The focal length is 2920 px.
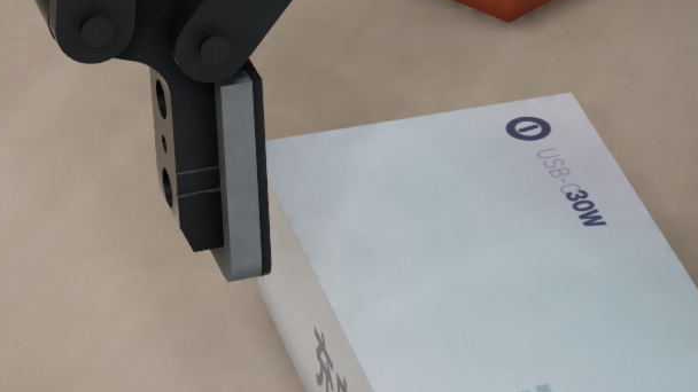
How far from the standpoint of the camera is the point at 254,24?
0.44 metres

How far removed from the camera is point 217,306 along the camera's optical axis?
54.9 centimetres

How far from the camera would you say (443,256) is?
1.649 feet

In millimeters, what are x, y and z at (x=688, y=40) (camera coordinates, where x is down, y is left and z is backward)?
(-34, -74, -635)

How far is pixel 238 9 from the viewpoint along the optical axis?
43.9cm

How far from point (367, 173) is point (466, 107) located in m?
0.09

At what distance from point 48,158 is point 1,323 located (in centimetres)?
6.1

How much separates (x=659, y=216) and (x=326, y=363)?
0.325 ft

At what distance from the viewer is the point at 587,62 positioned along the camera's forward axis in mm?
627

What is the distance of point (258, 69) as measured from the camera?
2.063 ft

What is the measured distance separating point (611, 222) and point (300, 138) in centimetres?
6.4

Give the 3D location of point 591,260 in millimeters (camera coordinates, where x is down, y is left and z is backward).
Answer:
(11, -42, -500)

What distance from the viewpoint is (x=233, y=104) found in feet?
1.47

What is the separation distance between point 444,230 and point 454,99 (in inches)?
4.29

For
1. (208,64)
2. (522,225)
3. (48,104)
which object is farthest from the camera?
(48,104)

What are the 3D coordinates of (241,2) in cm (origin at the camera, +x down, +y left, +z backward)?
(-2.9, 1.6, -43.9)

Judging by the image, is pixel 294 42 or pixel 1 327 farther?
pixel 294 42

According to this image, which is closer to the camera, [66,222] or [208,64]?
[208,64]

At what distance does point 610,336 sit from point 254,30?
8.4 cm

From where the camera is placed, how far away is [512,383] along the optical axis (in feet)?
1.54

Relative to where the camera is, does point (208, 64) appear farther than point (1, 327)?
No

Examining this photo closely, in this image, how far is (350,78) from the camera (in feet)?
2.05

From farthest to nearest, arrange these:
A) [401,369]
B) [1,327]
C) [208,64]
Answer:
[1,327]
[401,369]
[208,64]
